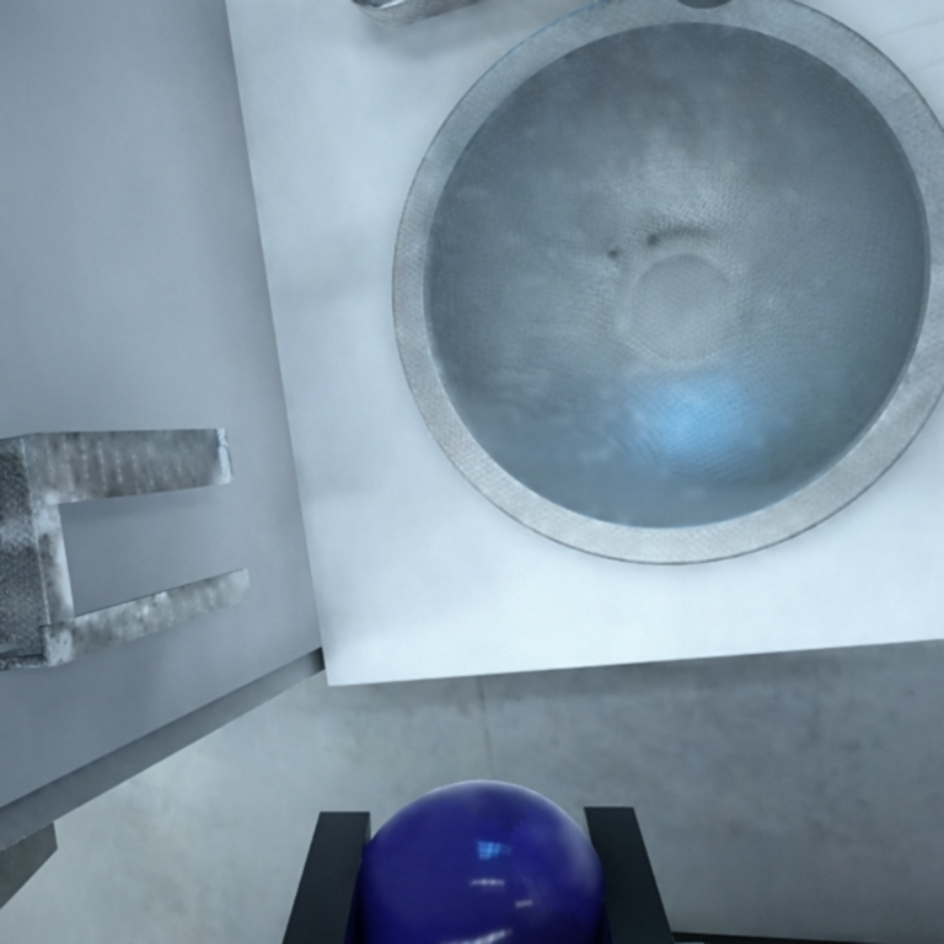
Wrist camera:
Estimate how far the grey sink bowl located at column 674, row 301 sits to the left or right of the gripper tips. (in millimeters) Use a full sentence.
The left/right displacement of the grey sink bowl located at column 674, row 301 relative to the tool tip is 72 mm right.
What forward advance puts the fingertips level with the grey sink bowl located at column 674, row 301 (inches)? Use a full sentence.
The axial distance from the jaws to the grey sink bowl located at column 674, row 301 is 9.0 in.
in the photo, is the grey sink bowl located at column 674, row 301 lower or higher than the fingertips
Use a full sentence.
The grey sink bowl located at column 674, row 301 is higher in the photo.
